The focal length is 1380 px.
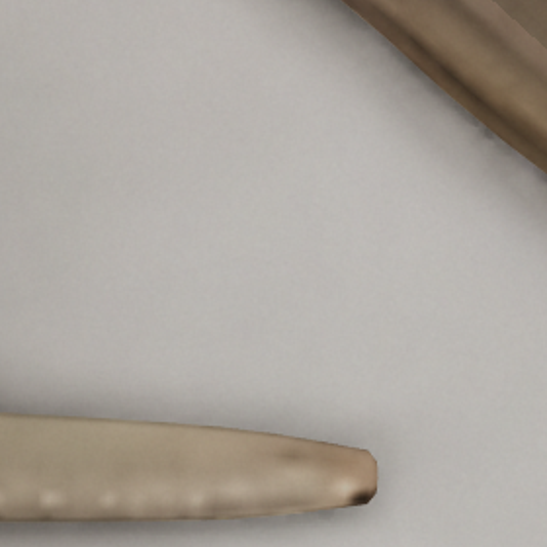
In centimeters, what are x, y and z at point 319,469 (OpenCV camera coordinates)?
(0.7, 3.1, 21.8)

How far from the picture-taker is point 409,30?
228 millimetres

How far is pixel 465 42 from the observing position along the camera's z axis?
22.0 cm

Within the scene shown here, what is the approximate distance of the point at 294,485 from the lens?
0.22 meters

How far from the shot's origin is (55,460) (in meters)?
0.21

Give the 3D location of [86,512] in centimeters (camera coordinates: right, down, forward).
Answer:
(-2.8, 3.6, 20.8)

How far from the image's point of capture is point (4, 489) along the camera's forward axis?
0.20 metres

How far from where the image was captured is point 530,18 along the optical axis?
21.2 centimetres

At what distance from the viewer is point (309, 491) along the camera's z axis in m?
0.22

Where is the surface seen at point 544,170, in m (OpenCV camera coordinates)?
(0.046, -0.017, 0.239)

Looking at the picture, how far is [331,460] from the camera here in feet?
0.72

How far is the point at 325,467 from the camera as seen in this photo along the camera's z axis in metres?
0.22
